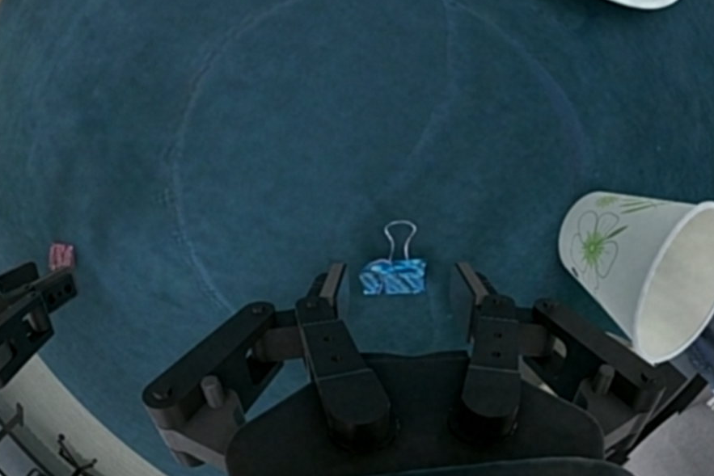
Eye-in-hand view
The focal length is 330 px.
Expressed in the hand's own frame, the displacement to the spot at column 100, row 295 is 22 centimetres left, 3 centimetres down and 2 centimetres forward.
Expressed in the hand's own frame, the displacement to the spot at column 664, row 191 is 18 centimetres right, 4 centimetres up and 2 centimetres forward.
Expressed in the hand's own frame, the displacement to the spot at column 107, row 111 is 18 centimetres left, 10 centimetres up and 2 centimetres forward.
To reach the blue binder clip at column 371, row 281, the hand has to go left.
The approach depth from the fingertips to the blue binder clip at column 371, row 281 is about 1 centimetre.
